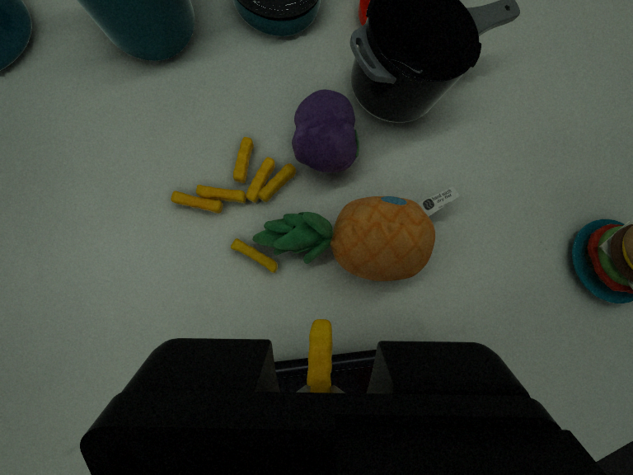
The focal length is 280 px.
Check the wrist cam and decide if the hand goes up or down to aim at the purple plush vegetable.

up

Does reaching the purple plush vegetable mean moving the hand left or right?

right

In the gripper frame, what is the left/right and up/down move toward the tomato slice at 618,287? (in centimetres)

right 32.4, down 3.2

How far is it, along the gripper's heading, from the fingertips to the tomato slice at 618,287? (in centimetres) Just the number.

16.2

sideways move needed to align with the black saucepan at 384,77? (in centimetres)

right 5.9

